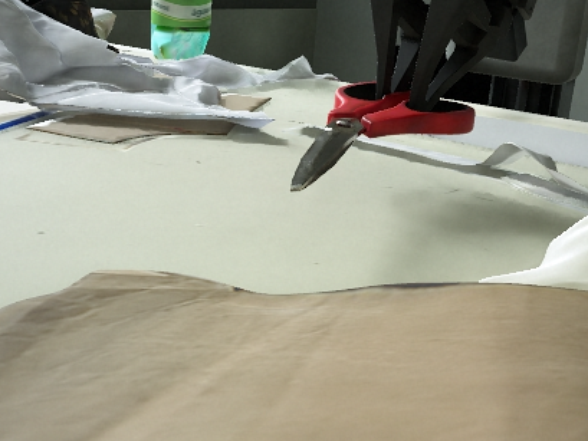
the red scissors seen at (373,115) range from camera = 47.7 centimeters
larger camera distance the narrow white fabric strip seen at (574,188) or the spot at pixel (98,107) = the spot at pixel (98,107)
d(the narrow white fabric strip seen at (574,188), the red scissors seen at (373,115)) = 16.7 centimeters
